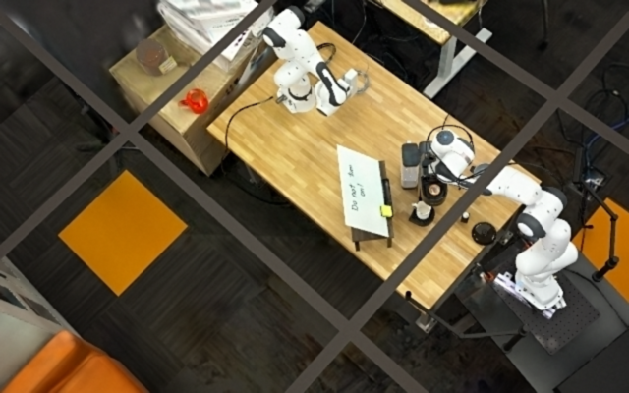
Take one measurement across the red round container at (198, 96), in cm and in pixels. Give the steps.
Actual size ≈ 13.0 cm
Edge pixels: (186, 95), (204, 112)
Size in the image = √((204 − 186)² + (112 − 95)²) = 25 px
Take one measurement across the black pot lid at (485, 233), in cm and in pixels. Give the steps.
Actual size ≈ 12.3 cm
Edge pixels: (471, 233), (497, 233)
Size in the image = 497 − 471 = 26 px
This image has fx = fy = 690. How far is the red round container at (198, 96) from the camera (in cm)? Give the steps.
Distance from the camera = focal length × actual size / size in the image = 690 × 13.0 / 25 = 358.8 cm
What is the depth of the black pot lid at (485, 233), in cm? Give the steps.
Distance from the camera = focal length × actual size / size in the image = 690 × 12.3 / 26 = 326.4 cm
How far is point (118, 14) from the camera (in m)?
3.76
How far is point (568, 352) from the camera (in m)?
3.13
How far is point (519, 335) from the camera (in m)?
2.77
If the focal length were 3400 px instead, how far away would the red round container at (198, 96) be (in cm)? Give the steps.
Distance from the camera = focal length × actual size / size in the image = 3400 × 13.0 / 25 = 1768.0 cm
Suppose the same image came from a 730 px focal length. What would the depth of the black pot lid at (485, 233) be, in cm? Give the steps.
Distance from the camera = focal length × actual size / size in the image = 730 × 12.3 / 26 = 345.3 cm
